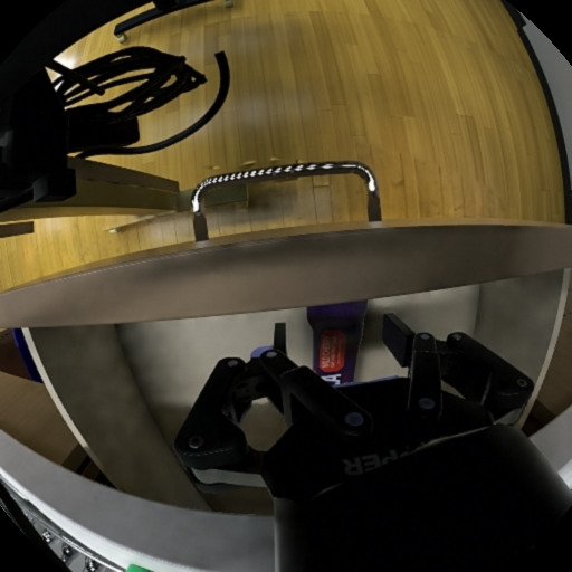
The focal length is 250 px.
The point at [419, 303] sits 0.191 m from the camera.
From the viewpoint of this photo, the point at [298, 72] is 0.695 m away.
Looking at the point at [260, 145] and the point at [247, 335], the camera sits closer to the point at [247, 335].
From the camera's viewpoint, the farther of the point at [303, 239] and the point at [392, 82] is the point at [392, 82].
